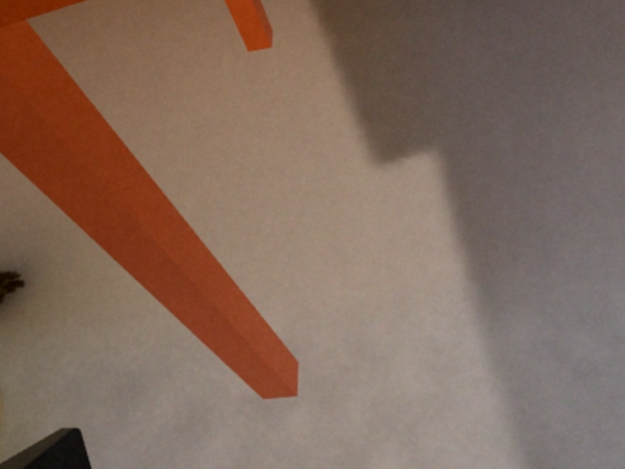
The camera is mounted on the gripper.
Depth of the spot at pixel (257, 49) from the viewer (cm)? Use a full sentence.
The estimated depth of the spot at pixel (257, 49) from the camera is 118.7 cm.
I need to know which is nearer the camera, the spot at pixel (145, 179) or the spot at pixel (0, 129). Use a full sentence.
Looking at the spot at pixel (145, 179) and the spot at pixel (0, 129), the camera sits closer to the spot at pixel (0, 129).
How far away from the viewer does the spot at pixel (146, 246) sit (cm)? Use a full sentence.
The camera's distance to the spot at pixel (146, 246) comes out to 50.9 cm.
Say how far the spot at pixel (150, 197) is from the spot at pixel (261, 13). Give it in cm. Use a full sentence.
The distance from the spot at pixel (150, 197) to the spot at pixel (261, 13) is 74.0 cm.
Say which is nearer to the lens: the spot at pixel (51, 62) or the spot at pixel (150, 197). Use a full sentence.
In the comparison between the spot at pixel (51, 62) and the spot at pixel (150, 197), the closer to the camera is the spot at pixel (51, 62).
